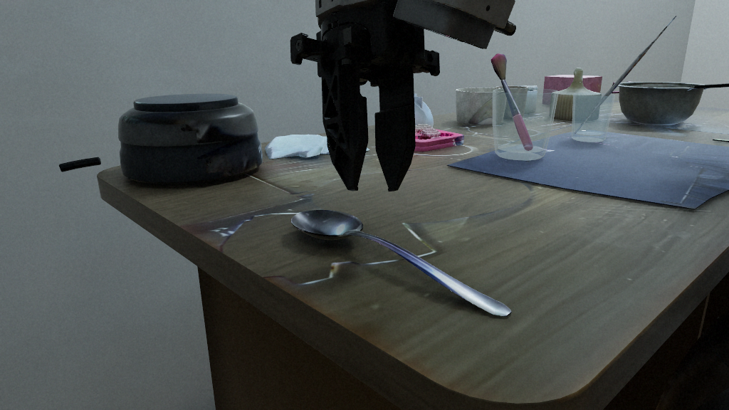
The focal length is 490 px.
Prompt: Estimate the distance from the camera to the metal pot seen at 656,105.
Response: about 77.6cm

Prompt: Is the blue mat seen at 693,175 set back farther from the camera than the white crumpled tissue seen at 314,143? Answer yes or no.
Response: no

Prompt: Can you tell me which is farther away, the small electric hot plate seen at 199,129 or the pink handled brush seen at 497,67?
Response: the pink handled brush

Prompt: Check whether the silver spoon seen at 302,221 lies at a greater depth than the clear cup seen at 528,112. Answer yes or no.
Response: no

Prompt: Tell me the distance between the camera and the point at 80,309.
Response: about 86.5cm

